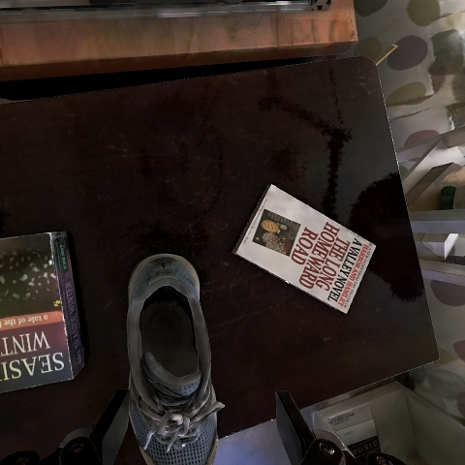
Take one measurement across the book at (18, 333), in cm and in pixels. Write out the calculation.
True size ≈ 16.6 cm
Opposite edges: (3, 238), (28, 387)
Size in pixels = √((28 − 3)² + (387 − 238)²) = 151 px
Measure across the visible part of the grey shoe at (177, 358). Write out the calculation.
True size ≈ 7.3 cm
Opposite edges: (128, 360), (211, 358)
Size in pixels = √((211 − 128)² + (360 − 358)²) = 83 px
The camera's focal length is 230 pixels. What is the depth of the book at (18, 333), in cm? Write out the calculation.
Distance = focal length × true size / size in pixels = 230 × 16.6 / 151 = 25.3 cm
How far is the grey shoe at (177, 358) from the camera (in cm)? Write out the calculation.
Distance = focal length × true size / size in pixels = 230 × 7.3 / 83 = 20.2 cm
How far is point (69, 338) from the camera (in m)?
0.27
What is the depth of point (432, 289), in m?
0.91
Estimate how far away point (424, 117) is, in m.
0.83
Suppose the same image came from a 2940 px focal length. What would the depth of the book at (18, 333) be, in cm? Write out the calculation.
Distance = focal length × true size / size in pixels = 2940 × 16.6 / 151 = 323.2 cm
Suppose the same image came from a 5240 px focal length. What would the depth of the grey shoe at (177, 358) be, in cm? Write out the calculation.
Distance = focal length × true size / size in pixels = 5240 × 7.3 / 83 = 460.9 cm
